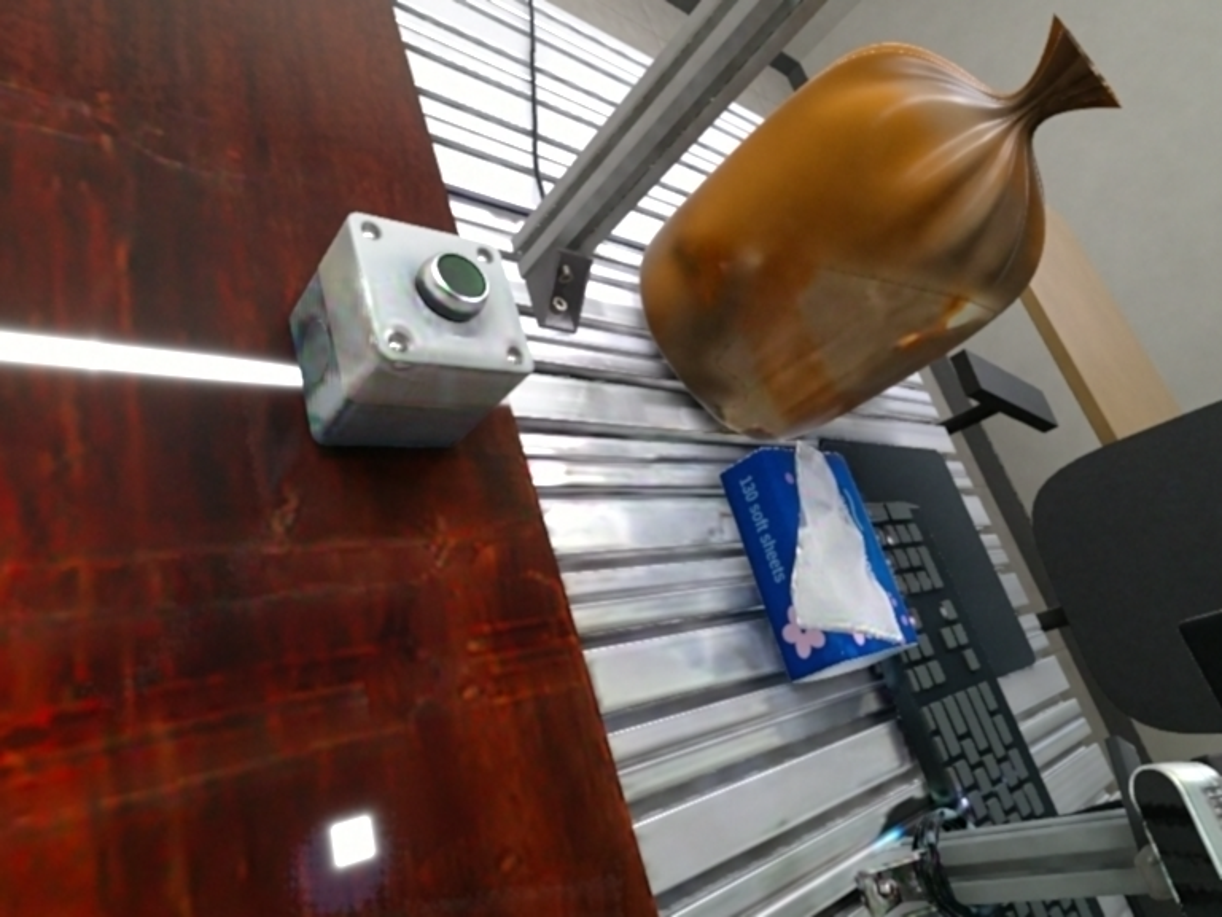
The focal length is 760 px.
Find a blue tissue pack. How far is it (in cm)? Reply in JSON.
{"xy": [828, 605], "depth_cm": 39.6}
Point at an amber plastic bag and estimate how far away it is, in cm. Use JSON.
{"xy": [817, 309], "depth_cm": 44.0}
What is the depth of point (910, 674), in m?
0.504
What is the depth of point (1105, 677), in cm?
119.0
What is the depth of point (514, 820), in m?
0.310
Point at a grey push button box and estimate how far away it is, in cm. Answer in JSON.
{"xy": [420, 379], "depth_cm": 30.4}
